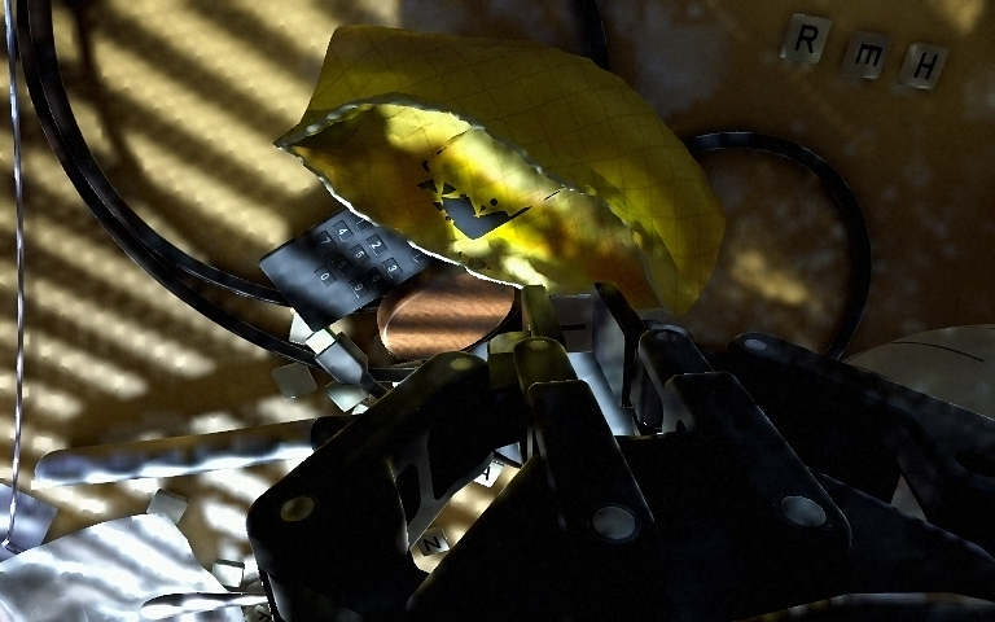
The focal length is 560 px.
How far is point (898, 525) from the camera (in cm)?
8.0
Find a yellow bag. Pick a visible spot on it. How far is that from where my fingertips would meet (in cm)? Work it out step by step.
Where the fingertips would meet: at (566, 312), depth: about 17.3 cm
Yellow bag: at (625, 217), depth: about 25.7 cm
Forward = object depth - fingertip depth = 25.7 - 17.3 = 8.4 cm
Right of the fingertips: about 3.7 cm
Down from the fingertips: about -4.4 cm
Distance = sqrt(forward^2 + right^2 + down^2) = sqrt(8.4^2 + 3.7^2 + (-4.4)^2) = 10.2 cm
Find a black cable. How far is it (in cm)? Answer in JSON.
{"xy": [340, 360], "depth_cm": 28.4}
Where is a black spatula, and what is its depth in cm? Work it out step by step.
Position in the image: (167, 450)
Edge pixels: (196, 435), (201, 472)
Apparent size = sqrt((201 - 196)^2 + (472 - 435)^2) = 37 px
True size: about 2.0 cm
Distance from the camera = focal length * true size / apparent size = 560 * 2.0 / 37 = 30.3 cm
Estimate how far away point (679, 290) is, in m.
0.275
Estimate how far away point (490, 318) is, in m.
0.287
